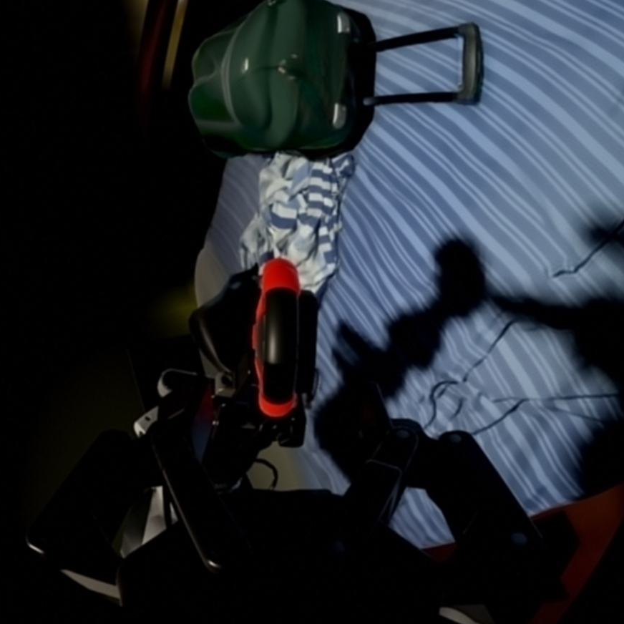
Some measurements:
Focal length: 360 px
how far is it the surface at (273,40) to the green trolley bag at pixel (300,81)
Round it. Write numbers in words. Eight centimetres.
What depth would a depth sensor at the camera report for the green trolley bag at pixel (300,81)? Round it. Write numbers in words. Forty-nine centimetres.
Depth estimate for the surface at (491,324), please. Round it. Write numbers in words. Forty-six centimetres.
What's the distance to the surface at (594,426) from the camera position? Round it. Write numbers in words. Thirty-five centimetres.
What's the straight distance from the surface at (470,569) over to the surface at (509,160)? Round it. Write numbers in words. Forty-six centimetres.
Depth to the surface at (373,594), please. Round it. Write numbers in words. Seven centimetres.
